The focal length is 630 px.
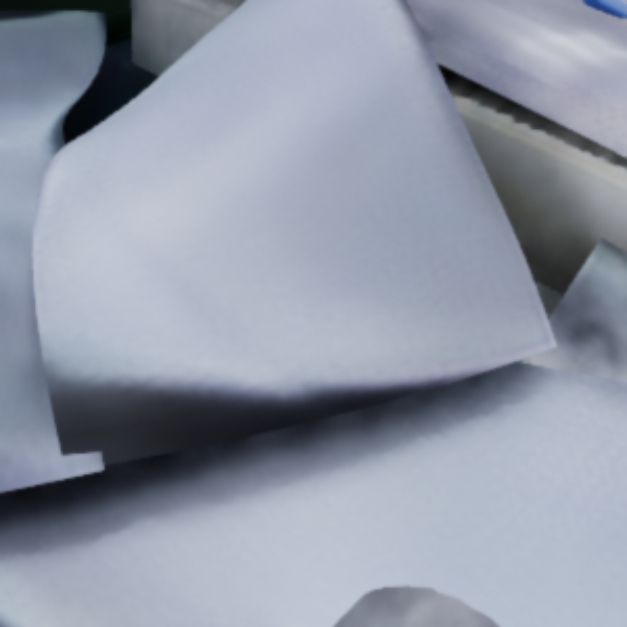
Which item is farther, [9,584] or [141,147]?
[141,147]

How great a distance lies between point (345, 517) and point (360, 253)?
0.101 ft

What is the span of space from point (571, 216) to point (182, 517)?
0.270ft

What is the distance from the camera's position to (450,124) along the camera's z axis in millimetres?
75

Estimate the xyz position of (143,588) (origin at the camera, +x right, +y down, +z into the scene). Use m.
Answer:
(-0.018, 0.030, 0.062)

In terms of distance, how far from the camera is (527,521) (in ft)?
0.21

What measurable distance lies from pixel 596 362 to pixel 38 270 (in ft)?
0.24

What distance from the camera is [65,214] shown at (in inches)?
2.98

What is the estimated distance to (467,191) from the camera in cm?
7.4

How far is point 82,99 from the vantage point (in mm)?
171

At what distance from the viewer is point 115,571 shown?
0.06 metres

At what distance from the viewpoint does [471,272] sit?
0.07 m

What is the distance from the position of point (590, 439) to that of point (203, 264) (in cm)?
5.0

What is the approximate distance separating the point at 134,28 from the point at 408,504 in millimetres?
171

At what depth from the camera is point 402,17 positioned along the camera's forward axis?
78 millimetres

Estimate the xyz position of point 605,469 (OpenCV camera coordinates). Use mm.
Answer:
(33, 19, 66)

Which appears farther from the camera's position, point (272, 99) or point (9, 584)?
point (272, 99)

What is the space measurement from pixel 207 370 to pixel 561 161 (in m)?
0.07

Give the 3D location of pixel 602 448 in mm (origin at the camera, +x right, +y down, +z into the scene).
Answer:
(34, 17, 68)

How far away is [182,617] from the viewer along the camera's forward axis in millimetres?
60
